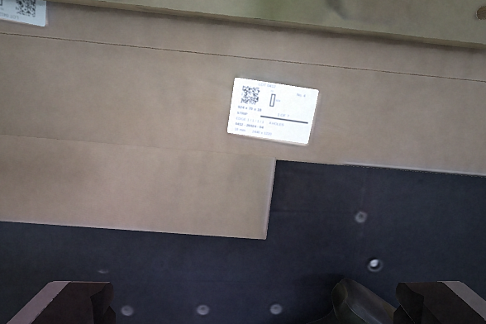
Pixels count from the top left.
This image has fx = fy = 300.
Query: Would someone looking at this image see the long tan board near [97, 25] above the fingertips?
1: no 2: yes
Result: 2
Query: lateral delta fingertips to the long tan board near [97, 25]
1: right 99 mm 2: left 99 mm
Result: 2
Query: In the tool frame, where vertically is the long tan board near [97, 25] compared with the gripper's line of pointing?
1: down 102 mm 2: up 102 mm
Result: 2
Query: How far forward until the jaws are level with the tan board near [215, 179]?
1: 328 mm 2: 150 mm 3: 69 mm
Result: 2
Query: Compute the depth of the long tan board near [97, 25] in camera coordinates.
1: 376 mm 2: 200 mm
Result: 2
